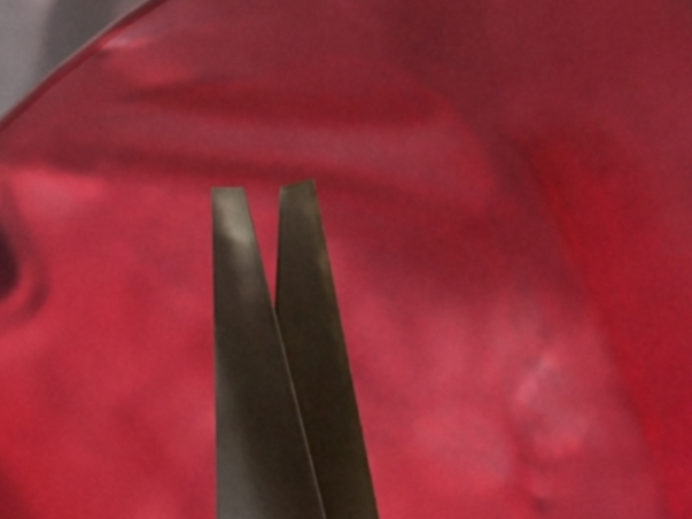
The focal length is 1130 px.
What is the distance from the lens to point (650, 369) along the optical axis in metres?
0.320

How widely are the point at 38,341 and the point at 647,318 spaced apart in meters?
0.173

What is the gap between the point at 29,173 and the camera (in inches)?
12.74

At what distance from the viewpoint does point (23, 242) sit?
32.6cm

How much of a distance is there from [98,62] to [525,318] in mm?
141

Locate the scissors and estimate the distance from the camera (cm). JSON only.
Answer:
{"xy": [295, 399], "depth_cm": 13.9}

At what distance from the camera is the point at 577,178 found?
1.039 feet

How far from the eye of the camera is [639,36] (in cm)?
31.1

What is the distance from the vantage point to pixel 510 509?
326 mm

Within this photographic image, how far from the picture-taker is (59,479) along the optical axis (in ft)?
1.088

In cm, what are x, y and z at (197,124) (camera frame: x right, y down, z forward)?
(-4.2, -3.8, 32.2)

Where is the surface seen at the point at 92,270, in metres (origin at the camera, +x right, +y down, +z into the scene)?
(-0.072, 0.003, 0.327)

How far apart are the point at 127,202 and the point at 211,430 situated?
0.227 feet

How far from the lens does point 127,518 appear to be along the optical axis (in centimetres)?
33.2

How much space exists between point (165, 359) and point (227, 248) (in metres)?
0.198
